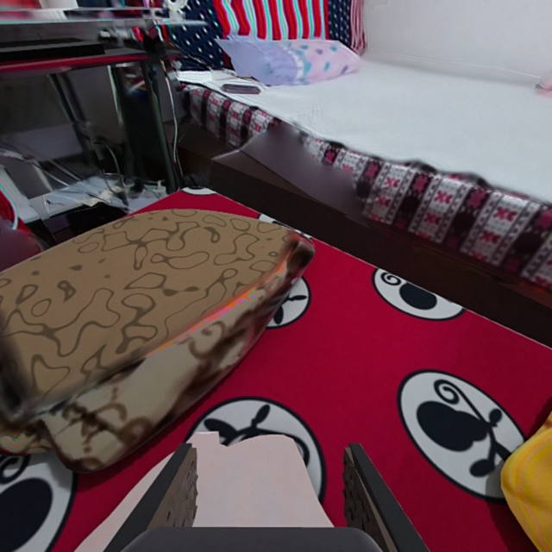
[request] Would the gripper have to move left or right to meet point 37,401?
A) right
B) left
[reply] B
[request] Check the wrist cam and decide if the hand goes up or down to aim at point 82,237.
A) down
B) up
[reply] B
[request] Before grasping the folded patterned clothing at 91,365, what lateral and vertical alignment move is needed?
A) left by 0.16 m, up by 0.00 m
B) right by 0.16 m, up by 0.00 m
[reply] A
